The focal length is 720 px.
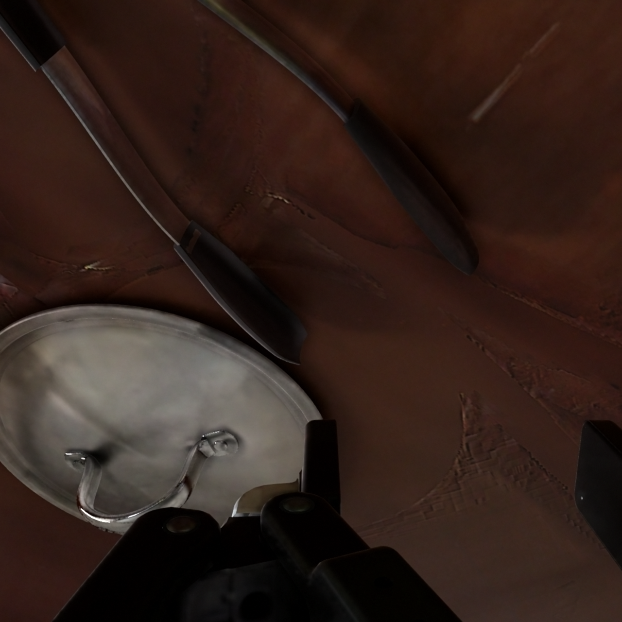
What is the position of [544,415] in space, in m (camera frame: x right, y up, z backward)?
(0.110, -0.049, -0.336)

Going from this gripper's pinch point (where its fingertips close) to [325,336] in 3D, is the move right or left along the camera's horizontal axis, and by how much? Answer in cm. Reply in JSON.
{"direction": "left", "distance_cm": 2.6}

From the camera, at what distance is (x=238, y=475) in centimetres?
38.0

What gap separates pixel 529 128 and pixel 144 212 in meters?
0.150

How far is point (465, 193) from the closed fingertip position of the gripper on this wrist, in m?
0.126

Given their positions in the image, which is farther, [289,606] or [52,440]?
[52,440]

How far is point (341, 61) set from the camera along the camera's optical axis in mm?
239

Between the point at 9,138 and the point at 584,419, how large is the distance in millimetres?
276

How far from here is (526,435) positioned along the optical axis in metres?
0.346

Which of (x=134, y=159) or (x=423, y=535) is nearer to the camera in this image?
(x=134, y=159)

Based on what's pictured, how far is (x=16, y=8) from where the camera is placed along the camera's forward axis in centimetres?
22.8

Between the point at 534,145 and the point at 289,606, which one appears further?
the point at 534,145

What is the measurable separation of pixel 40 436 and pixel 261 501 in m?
0.289

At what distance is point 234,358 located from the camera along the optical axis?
1.079 feet

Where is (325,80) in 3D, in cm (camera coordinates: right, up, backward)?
(0.5, 7.3, -22.6)

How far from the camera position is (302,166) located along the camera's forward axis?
26.6cm

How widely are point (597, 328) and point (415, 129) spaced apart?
4.68 inches

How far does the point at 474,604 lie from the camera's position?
45.6 centimetres

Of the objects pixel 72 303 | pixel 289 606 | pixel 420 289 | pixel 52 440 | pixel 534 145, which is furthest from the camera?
pixel 52 440

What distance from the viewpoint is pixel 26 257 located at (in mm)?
313

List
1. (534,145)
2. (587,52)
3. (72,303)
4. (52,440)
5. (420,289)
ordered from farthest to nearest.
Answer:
1. (52,440)
2. (72,303)
3. (420,289)
4. (534,145)
5. (587,52)

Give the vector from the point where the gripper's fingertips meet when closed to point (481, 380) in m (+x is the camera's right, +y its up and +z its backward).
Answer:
(0.045, 0.001, -0.158)

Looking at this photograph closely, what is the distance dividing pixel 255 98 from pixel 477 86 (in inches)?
2.99

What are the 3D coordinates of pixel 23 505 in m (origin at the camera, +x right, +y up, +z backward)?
(-0.180, -0.121, -0.448)

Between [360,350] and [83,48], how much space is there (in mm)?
167

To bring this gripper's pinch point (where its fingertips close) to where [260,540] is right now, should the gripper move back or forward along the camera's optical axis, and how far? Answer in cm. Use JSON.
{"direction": "back", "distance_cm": 5.0}

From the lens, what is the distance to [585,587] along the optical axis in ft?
1.398
